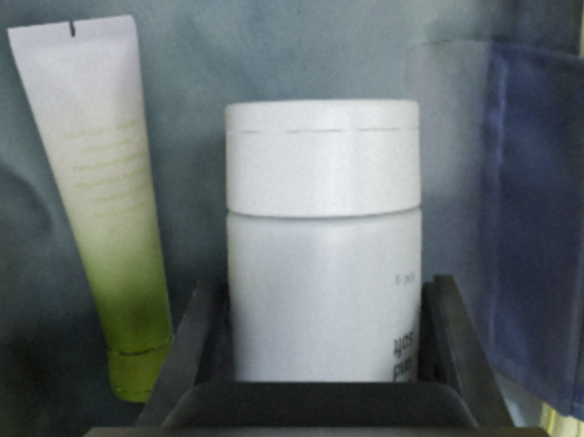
Where along the depth axis is the green-white tube located at (89, 65), counting from the camera? Tell me briefly.

Estimated at 207 mm.

Checking: how far is the surface at (112, 10) from my camera right now? Answer in a sentence.

It's roughly 210 mm from the lens.

If I'm looking through this camera, how far away is the surface at (277, 178)? Tell me briefly.

Around 118 mm.

Is the surface at (84, 67) less than 84 mm away from where the picture was taken?

No

More than 470 mm between the camera and the surface at (514, 128)?

No

I'd like to know the distance between the green-white tube located at (89, 65) and the surface at (10, 196). Tell me briefly.

Approximately 49 mm.

